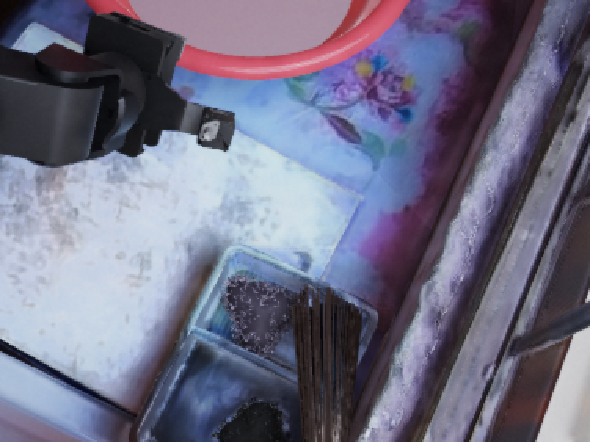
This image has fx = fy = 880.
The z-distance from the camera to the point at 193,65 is 820 mm.
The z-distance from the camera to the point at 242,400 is 833 mm.
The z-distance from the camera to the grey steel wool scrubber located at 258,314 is 830 mm.
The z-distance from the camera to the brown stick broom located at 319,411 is 720 mm.
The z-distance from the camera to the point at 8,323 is 831 mm.
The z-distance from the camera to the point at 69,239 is 861 mm.
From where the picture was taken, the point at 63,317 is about 838 mm away.
